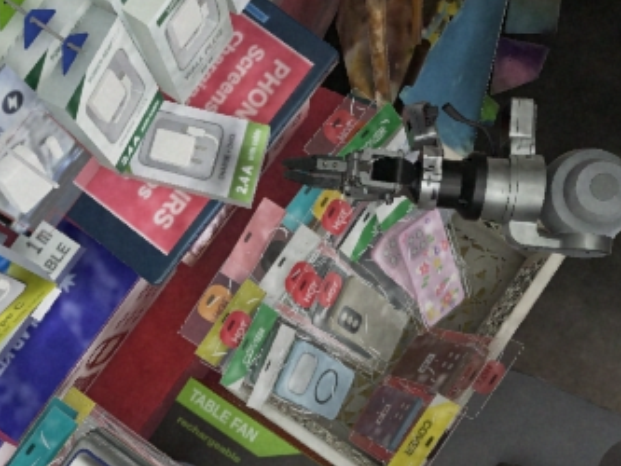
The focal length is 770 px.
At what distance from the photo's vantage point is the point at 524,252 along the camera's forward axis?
1135mm

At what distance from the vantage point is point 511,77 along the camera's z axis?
1.843 metres

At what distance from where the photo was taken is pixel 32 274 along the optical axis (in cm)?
69.4

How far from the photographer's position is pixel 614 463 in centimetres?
75.7

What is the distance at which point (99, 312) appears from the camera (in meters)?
0.893

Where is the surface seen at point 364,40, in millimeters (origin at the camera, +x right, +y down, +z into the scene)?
(105, -387, 1597)

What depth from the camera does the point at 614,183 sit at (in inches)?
29.48

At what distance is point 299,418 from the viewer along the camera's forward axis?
1.023 m

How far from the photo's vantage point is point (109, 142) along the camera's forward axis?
0.730 m

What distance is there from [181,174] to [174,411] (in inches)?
15.15

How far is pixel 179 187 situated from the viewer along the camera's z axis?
0.865 meters

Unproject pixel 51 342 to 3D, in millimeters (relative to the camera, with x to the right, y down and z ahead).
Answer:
(-307, 129, 886)

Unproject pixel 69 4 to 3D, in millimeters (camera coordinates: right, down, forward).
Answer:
(-203, -190, 649)
